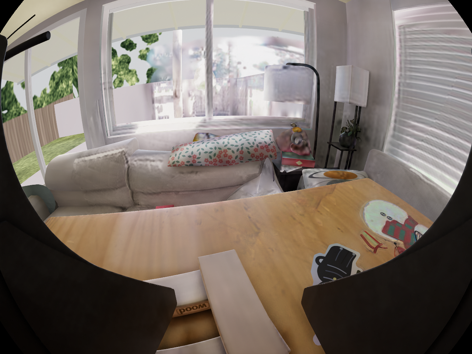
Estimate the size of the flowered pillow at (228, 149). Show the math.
Real size ≈ 69.4 cm
Opposite edges: (169, 158), (274, 143)
Size in pixels = sqrt((274 - 169)^2 + (158 - 143)^2) = 106 px
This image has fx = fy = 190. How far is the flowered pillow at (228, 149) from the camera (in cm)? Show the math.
Distance = focal length * real size / size in pixels = 190 * 69.4 / 106 = 124.4 cm
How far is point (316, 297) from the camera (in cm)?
6.8
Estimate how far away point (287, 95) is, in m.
1.104
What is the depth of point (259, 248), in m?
0.154
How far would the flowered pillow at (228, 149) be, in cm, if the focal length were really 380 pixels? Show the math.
Distance = focal length * real size / size in pixels = 380 * 69.4 / 106 = 248.8 cm
